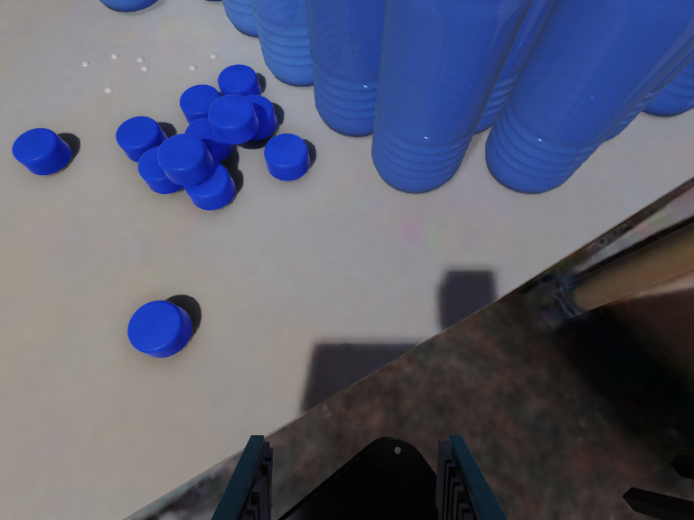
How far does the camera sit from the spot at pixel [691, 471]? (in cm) approx. 98.1 centimeters
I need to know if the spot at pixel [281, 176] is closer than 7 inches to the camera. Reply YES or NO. NO
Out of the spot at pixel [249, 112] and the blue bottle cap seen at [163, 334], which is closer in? the blue bottle cap seen at [163, 334]
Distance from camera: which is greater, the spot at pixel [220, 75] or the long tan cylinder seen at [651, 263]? the long tan cylinder seen at [651, 263]
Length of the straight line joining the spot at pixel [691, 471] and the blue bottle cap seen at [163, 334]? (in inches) approx. 54.3 inches
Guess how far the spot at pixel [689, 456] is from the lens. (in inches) approx. 39.8 inches
